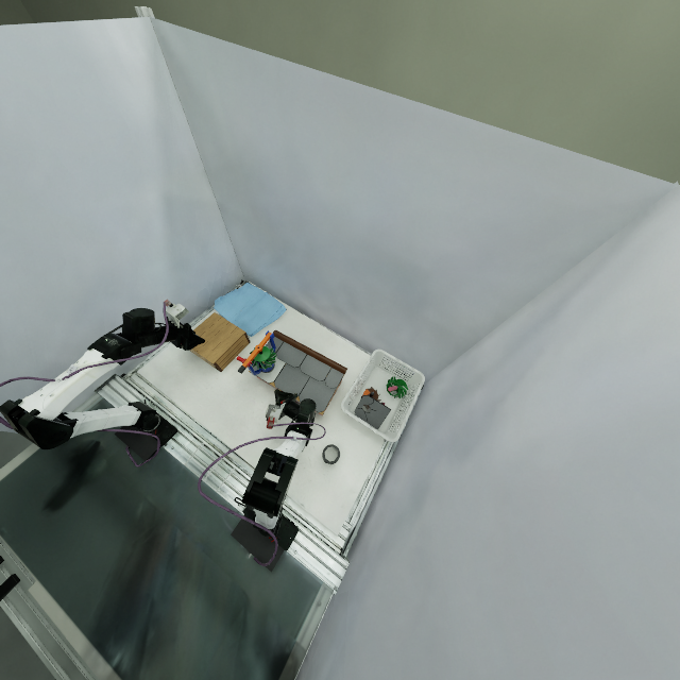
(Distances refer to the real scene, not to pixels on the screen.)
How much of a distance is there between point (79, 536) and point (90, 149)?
47.47 inches

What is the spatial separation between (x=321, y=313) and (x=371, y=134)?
82.1cm

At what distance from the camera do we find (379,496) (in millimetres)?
880

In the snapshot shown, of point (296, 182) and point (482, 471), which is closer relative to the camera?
point (482, 471)

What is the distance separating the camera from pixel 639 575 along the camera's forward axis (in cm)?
18.4

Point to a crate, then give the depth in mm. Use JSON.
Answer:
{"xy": [218, 337], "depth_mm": 1068}

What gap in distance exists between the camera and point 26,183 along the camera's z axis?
589 millimetres

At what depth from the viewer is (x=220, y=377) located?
3.529 ft

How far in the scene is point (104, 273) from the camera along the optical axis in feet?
2.706

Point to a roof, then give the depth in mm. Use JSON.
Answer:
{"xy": [330, 371], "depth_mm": 980}

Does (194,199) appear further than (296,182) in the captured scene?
Yes

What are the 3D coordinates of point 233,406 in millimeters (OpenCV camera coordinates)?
(-471, 293, 1017)

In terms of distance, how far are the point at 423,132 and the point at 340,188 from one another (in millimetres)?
261

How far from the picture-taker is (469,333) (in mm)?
814

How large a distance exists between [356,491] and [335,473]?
4.08 inches

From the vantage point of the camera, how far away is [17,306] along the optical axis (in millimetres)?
683

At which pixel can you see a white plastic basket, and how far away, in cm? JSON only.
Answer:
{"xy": [371, 378], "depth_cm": 113.9}

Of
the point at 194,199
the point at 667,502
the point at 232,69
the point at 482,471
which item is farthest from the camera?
the point at 194,199

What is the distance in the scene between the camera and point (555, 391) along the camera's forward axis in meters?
0.368

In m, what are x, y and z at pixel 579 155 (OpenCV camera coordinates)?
(0.418, -0.322, 0.402)
